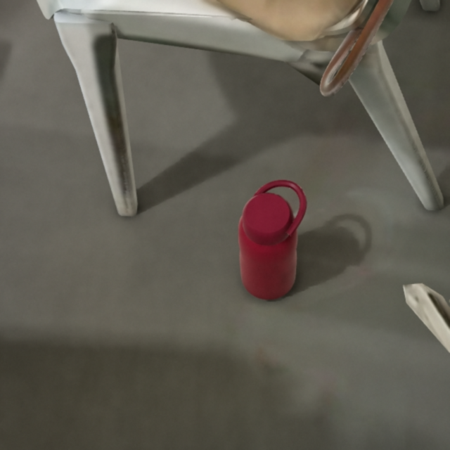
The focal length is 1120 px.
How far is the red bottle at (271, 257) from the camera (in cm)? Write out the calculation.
Physical size: about 6.6 cm
Edges: (239, 257), (296, 257)
Apparent size = 296 - 239 = 57 px
Distance = focal length * physical size / apparent size = 1120 * 6.6 / 57 = 129.7 cm
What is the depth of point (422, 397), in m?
1.31
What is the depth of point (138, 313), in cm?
136.8
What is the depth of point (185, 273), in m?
1.39
